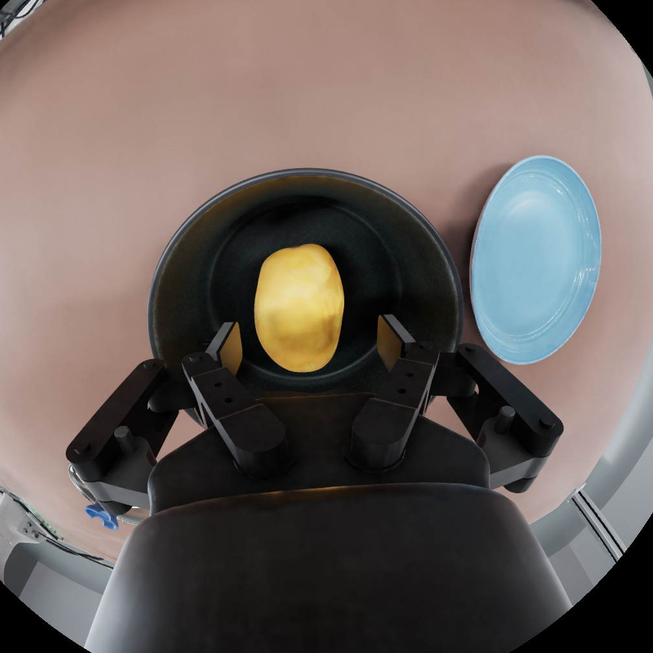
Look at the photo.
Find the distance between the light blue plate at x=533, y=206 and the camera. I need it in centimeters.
From the lens, the light blue plate at x=533, y=206 is about 20.4 cm away.

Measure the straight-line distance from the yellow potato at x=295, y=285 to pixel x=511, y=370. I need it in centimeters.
Pixel x=511, y=370 lies at a distance from the yellow potato at x=295, y=285 of about 26.8 cm.

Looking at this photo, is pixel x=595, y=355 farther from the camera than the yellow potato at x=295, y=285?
yes

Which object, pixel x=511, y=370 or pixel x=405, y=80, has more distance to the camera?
From the camera's viewpoint, the farther of pixel x=511, y=370 and pixel x=405, y=80 is pixel x=511, y=370.

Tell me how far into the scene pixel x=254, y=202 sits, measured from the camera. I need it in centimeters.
Measured from the camera, pixel x=254, y=202 is 16.0 cm away.

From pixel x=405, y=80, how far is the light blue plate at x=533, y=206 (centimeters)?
Measured in 3D, the distance from pixel x=405, y=80 to the light blue plate at x=533, y=206 is 16.2 cm.

